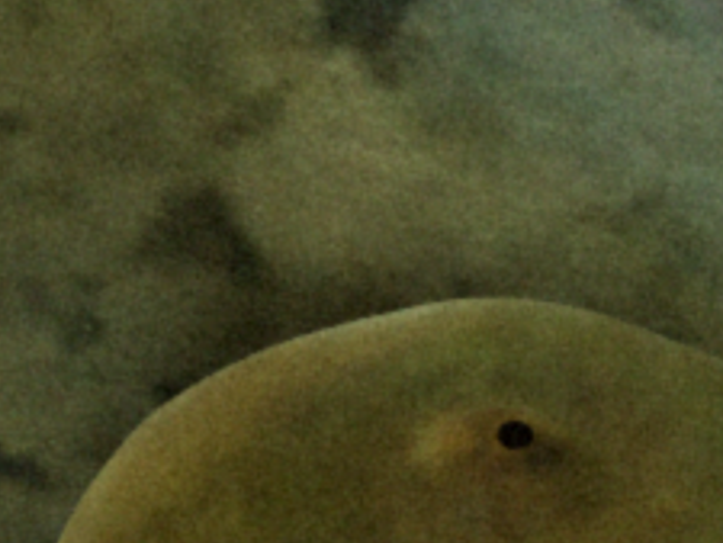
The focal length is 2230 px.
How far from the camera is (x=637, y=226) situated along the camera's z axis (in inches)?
6.04

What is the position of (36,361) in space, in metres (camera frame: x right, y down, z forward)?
(-0.023, 0.006, 0.156)

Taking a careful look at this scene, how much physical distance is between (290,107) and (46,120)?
1.6 centimetres

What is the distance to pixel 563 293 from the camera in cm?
15.5

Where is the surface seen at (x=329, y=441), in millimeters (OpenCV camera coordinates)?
(-2, 9, 117)

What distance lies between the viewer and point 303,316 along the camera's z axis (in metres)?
0.155

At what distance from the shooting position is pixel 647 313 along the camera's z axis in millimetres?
156

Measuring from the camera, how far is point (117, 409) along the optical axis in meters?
0.157

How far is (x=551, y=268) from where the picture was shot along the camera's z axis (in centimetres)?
15.4

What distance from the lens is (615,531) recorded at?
0.112 m

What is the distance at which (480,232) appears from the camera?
0.153 m

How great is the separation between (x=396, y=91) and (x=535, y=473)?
43 mm

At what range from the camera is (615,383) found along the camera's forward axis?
121 mm

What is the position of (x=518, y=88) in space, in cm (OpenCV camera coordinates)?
(1.0, -1.2, 15.0)
